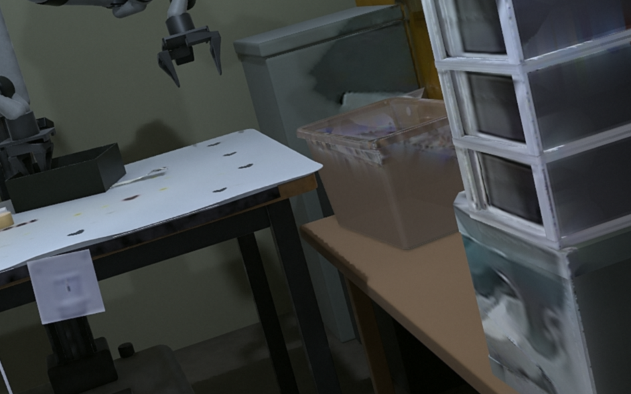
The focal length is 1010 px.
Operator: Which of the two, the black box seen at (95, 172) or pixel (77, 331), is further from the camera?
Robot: pixel (77, 331)
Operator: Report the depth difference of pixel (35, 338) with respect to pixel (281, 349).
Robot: 0.78 m
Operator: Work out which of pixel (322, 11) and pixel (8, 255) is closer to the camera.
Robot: pixel (8, 255)
